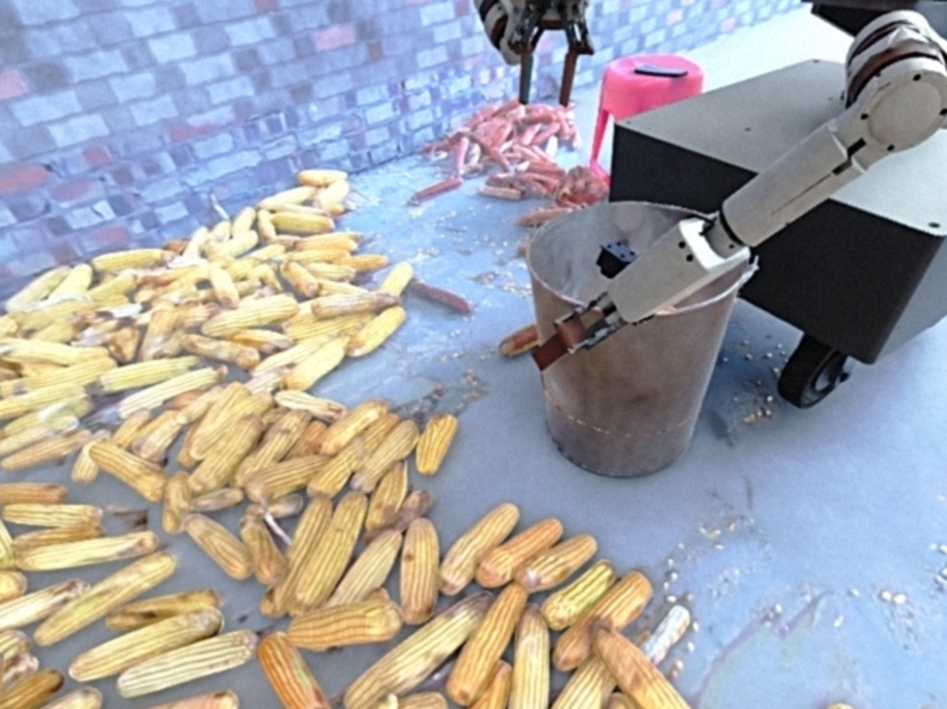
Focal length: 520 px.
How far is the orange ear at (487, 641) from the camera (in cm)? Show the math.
True span ≈ 16.5 cm
Opposite edges: (451, 699), (521, 588)
Apparent span = √((521 - 451)² + (699 - 588)²) = 131 px
Distance = focal length × true span / apparent span = 520 × 16.5 / 131 = 65.5 cm
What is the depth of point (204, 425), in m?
0.97
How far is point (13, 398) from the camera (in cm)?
108.4
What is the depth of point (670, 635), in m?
0.68
